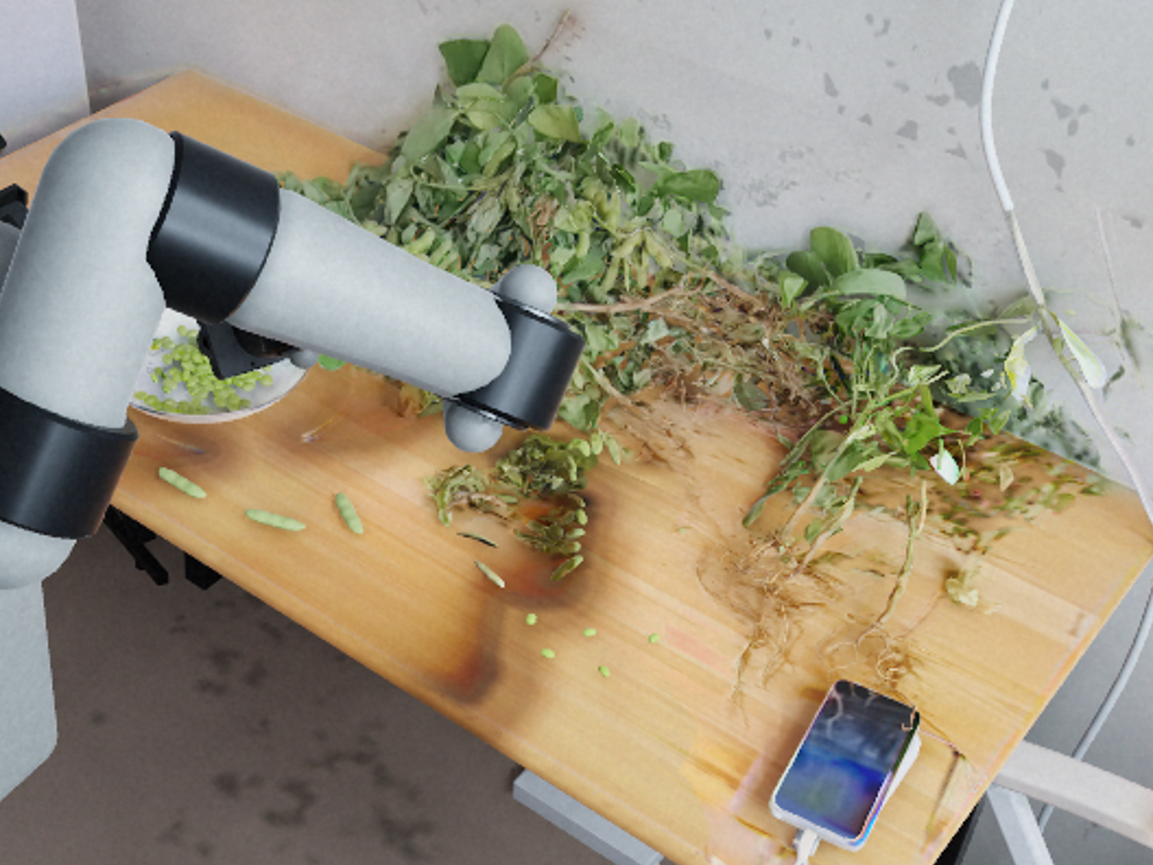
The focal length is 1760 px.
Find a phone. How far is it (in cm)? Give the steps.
Position in the image: (850, 743)
Edge pixels: (801, 741), (890, 785)
Size in pixels = sqrt((890 - 801)**2 + (785 - 741)**2) = 99 px
Physical size ~ 6.9 cm
Distance = focal length * physical size / size in pixels = 1760 * 6.9 / 99 = 122.7 cm
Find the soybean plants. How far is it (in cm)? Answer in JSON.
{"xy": [876, 333], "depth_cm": 150.1}
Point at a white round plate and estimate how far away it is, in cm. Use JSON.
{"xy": [289, 376], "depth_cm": 162.7}
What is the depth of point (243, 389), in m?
1.618
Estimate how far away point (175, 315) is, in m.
1.694
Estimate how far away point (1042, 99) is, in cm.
146.8
